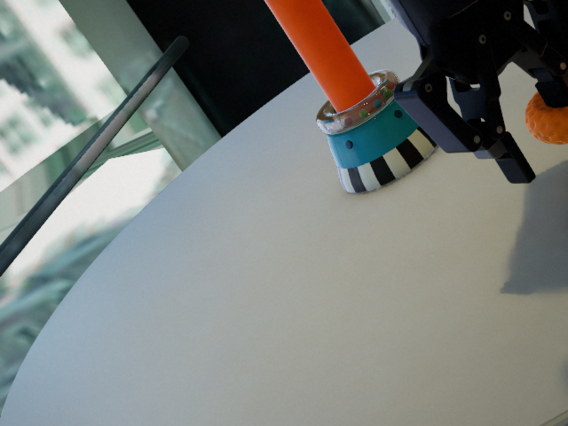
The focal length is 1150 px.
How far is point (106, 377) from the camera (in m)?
1.006
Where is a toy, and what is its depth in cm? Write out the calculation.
Position in the image: (374, 142)
Endpoints: (365, 121), (382, 155)
Apparent span = sqrt((382 - 365)^2 + (155 - 121)^2) = 38 px
True span ≈ 3.3 cm
Depth = focal length * true span / apparent span = 1150 * 3.3 / 38 = 99.9 cm
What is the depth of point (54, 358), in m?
1.123
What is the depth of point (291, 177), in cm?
116.4
